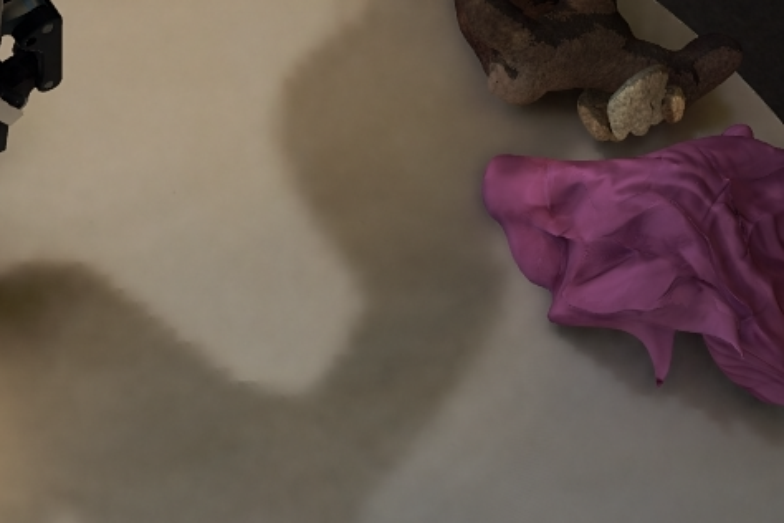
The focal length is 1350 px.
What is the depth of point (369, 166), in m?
0.902
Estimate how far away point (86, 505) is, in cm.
76.3
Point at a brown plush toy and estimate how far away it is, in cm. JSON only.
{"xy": [604, 62], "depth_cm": 92.7}
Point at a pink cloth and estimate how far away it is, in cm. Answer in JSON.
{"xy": [619, 235], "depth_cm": 85.6}
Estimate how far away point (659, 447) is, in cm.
86.5
